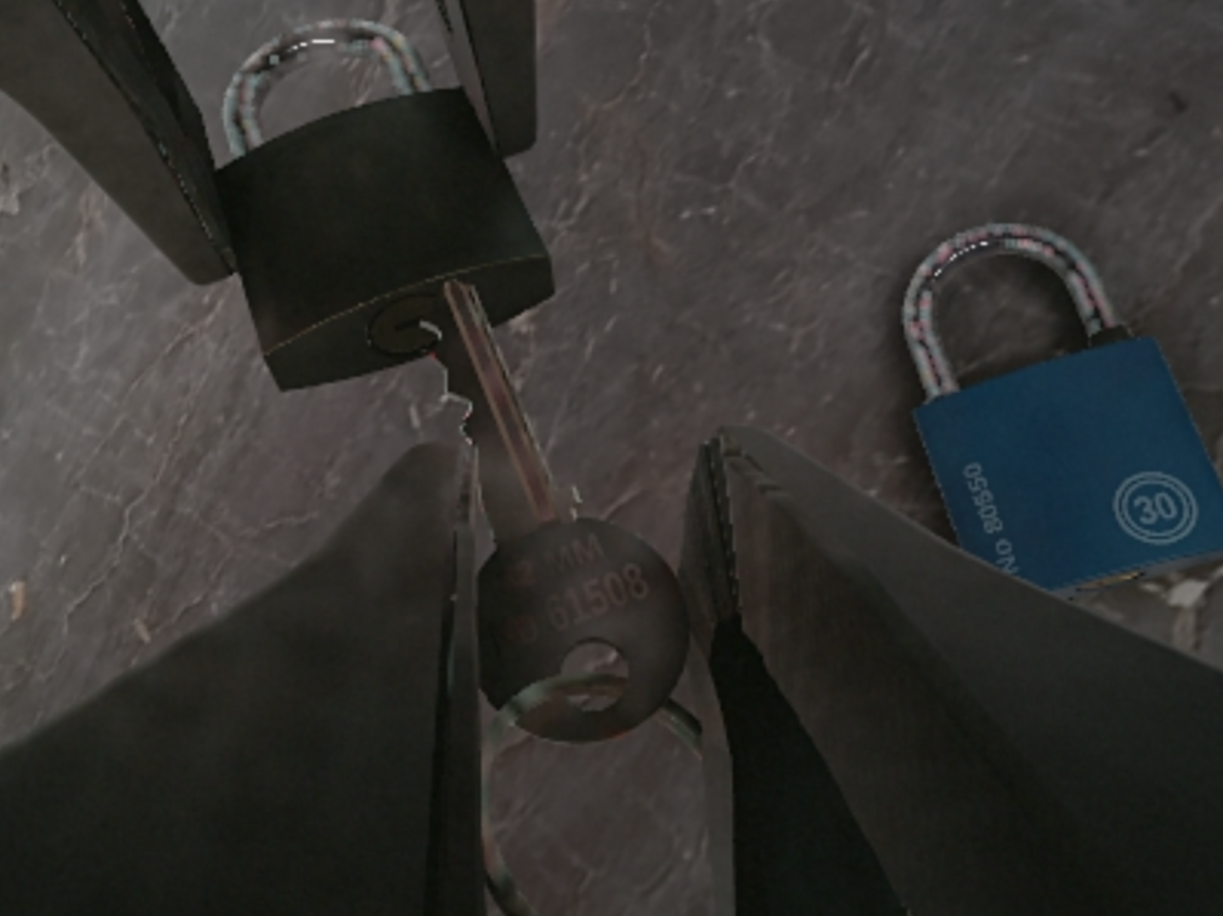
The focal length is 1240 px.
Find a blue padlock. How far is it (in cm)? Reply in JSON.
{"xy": [1120, 503], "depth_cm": 18.2}
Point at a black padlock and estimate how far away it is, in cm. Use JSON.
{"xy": [323, 249], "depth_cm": 13.1}
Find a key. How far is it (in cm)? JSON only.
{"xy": [534, 583], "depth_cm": 9.3}
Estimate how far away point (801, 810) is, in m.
0.077
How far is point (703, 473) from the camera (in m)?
0.091
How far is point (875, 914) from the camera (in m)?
0.073
